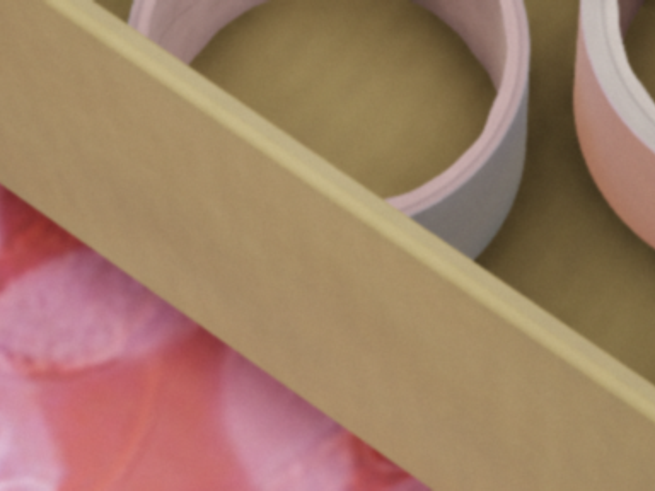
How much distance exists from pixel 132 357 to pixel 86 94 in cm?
16.3

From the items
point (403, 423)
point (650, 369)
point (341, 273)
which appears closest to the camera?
point (341, 273)

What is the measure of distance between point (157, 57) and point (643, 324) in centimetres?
21.0

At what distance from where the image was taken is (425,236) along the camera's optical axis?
0.536 metres

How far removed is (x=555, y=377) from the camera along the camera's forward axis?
535 mm

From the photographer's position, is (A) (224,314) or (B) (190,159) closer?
(B) (190,159)

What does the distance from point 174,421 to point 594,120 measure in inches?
4.43

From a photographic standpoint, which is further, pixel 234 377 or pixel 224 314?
pixel 234 377

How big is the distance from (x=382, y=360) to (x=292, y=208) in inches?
2.14

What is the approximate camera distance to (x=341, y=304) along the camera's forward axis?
58.5 cm

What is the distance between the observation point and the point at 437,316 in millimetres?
551

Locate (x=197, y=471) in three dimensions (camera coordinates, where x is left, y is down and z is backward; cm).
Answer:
(2.8, 4.9, -72.6)

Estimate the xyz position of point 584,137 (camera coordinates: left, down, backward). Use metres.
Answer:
(-0.056, -0.024, -0.735)

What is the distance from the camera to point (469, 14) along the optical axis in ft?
2.423

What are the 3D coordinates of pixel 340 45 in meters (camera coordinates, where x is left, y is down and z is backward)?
(-0.003, -0.045, -0.756)

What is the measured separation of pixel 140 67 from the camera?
0.545 meters

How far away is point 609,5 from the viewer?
2.306ft

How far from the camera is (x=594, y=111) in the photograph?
0.712 m

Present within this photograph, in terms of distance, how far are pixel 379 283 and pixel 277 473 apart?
0.174 meters

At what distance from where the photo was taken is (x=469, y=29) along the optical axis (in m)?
0.745

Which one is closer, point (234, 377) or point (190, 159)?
point (190, 159)

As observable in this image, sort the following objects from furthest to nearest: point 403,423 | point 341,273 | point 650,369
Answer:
point 650,369 > point 403,423 > point 341,273

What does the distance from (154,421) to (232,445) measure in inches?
0.71
